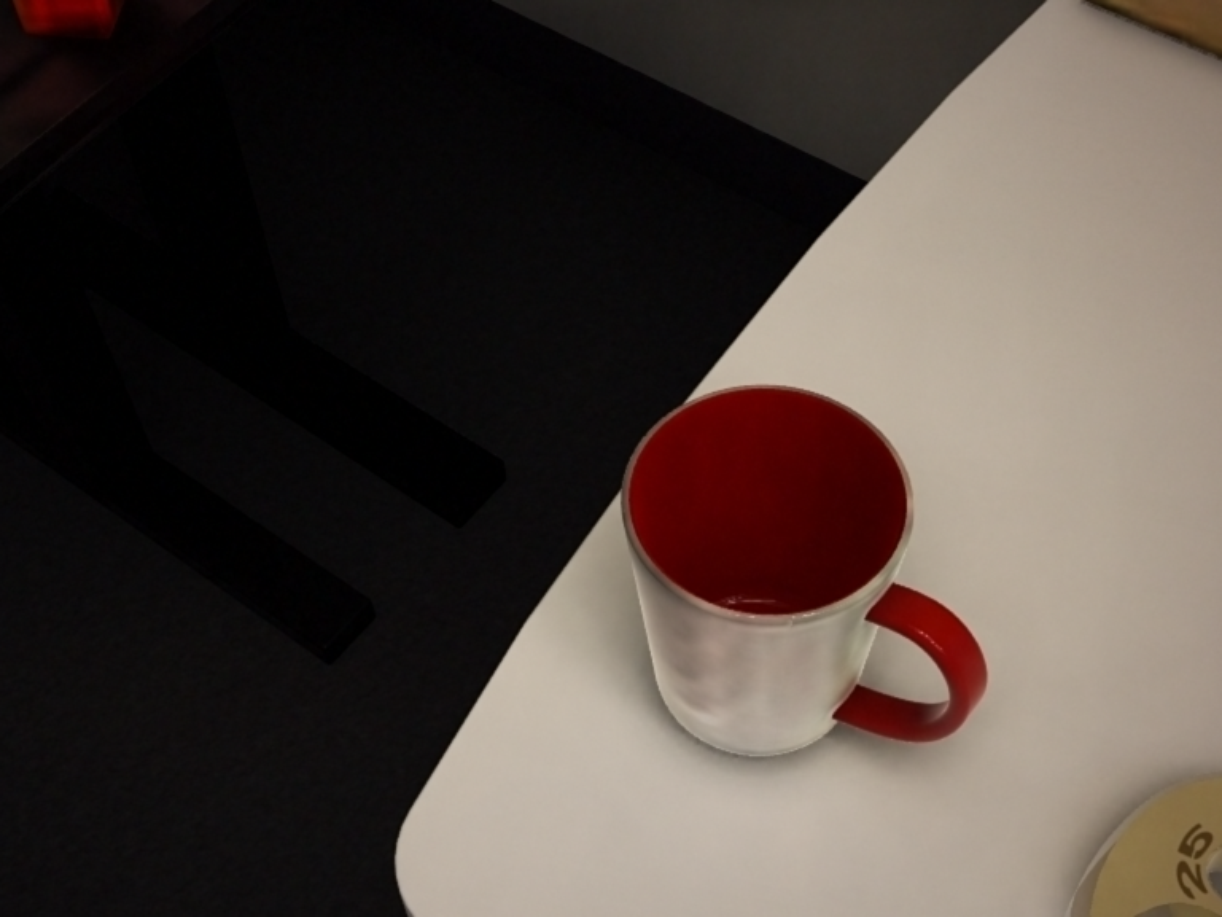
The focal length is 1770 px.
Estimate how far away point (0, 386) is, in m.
1.621
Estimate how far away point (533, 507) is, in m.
1.556
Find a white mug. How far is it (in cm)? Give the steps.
Pixel: (762, 508)
Edge pixels: (760, 385), (833, 727)
Size in the image = √((833 − 760)² + (727 − 385)²) = 350 px
Physical size ≈ 12.2 cm
Depth = focal length × physical size / size in the image = 1770 × 12.2 / 350 = 61.7 cm
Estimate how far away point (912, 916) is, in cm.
57.9
